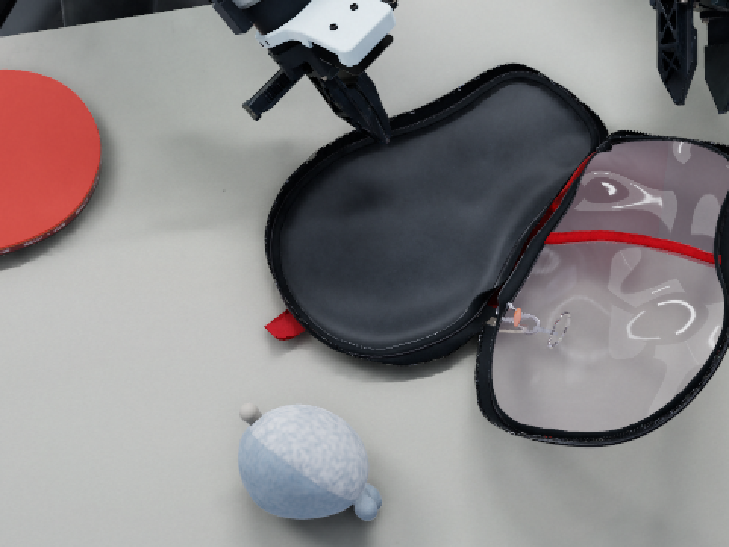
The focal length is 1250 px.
How far does the spot at pixel <259, 270> lie from the point of view of this shot?
Answer:
about 91.2 centimetres
Find the distance between the black table tennis paddle case at <499, 214> and the camera.
Answer:
about 92.9 centimetres
How far is the spot at pixel <29, 41> from me, looking through this camera?
Answer:
about 97.5 centimetres
